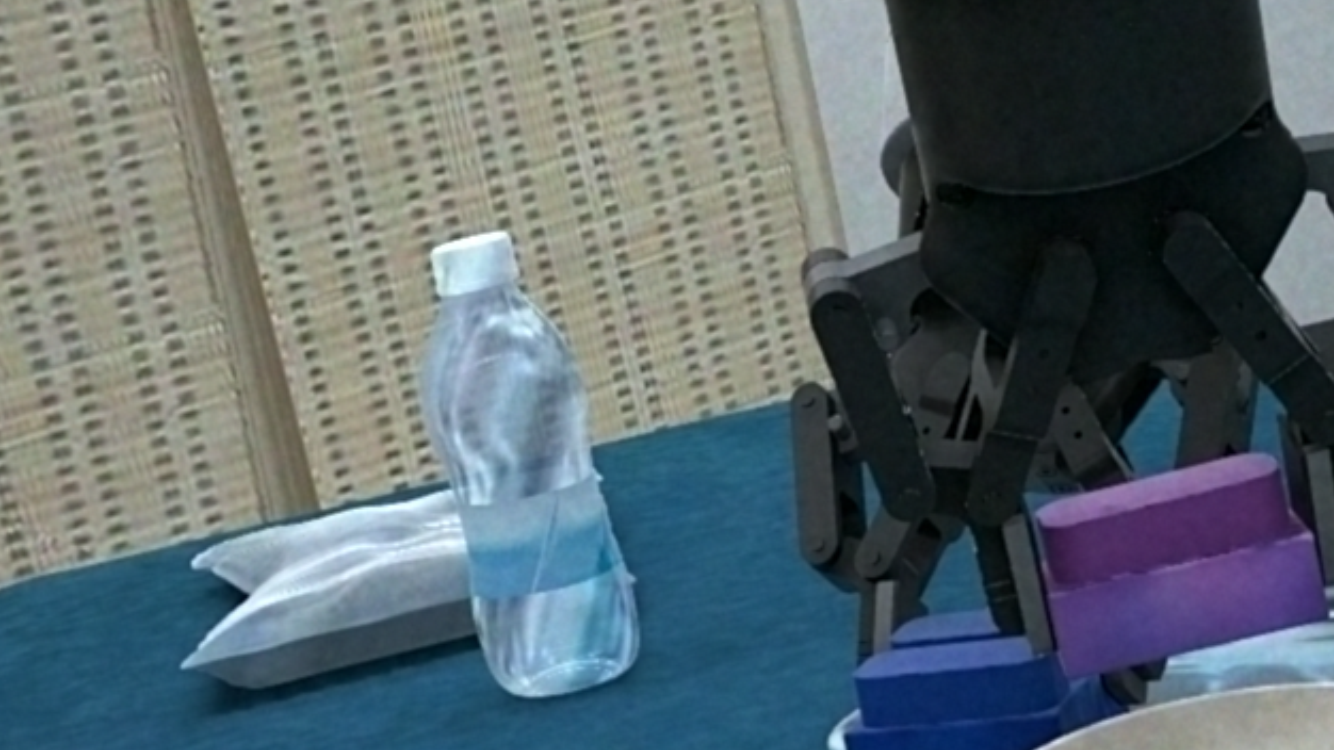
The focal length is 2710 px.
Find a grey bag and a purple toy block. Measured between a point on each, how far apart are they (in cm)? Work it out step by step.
Grey bag: at (371, 612), depth ≈ 112.5 cm
Purple toy block: at (1141, 593), depth ≈ 61.7 cm
Offset in the image plane ≈ 24.2 cm
Depth offset = 112.5 - 61.7 = 50.8 cm
Straight-line distance = √(offset in the image plane² + depth offset²) = √(24.2² + 50.8²) = 56.3 cm
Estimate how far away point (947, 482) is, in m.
0.607
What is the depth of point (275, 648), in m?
1.121
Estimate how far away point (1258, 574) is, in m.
0.616
